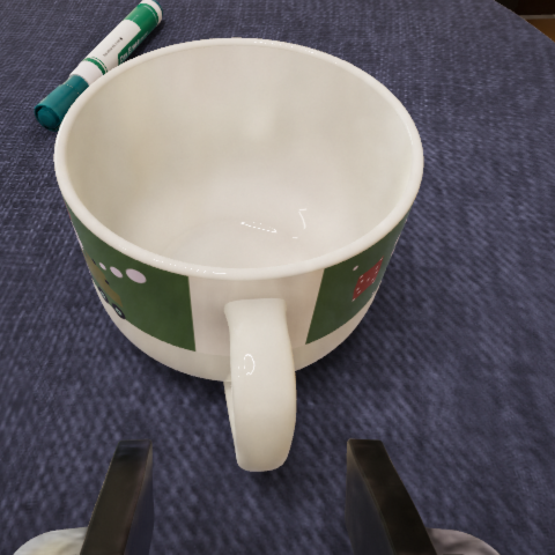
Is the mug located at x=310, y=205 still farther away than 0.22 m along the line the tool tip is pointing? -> No
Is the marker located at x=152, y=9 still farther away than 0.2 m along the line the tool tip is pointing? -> Yes
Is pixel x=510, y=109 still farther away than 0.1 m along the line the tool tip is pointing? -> Yes
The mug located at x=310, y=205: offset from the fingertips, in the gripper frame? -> Right: 0.032 m; up: 0.043 m; forward: 0.147 m
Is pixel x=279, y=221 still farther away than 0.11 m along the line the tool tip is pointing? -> Yes
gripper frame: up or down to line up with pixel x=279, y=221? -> Up
